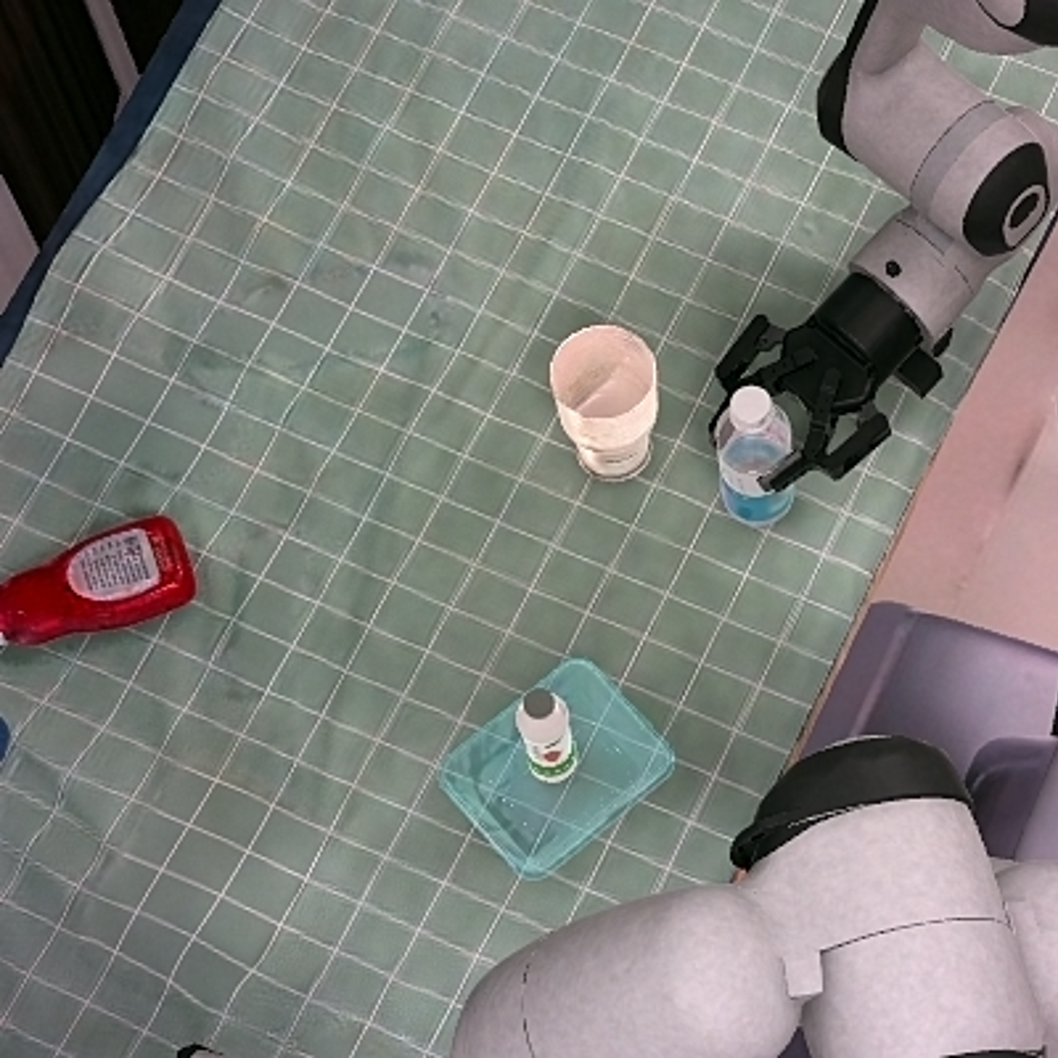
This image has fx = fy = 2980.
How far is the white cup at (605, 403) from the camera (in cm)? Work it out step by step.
Physical span: about 7.2 cm
Opposite edges: (558, 406), (655, 400)
Span in the image = sqrt((655 - 558)^2 + (406 - 400)^2) = 97 px
Depth = focal length * physical span / span in the image = 2980 * 7.2 / 97 = 221.2 cm
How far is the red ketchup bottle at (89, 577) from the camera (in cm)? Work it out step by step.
Physical span: about 7.1 cm
Opposite edges: (79, 545), (107, 631)
Span in the image = sqrt((107 - 79)^2 + (631 - 545)^2) = 90 px
Depth = focal length * physical span / span in the image = 2980 * 7.1 / 90 = 235.1 cm
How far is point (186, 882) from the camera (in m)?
2.171
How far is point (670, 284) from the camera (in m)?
2.377
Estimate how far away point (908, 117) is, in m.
2.136
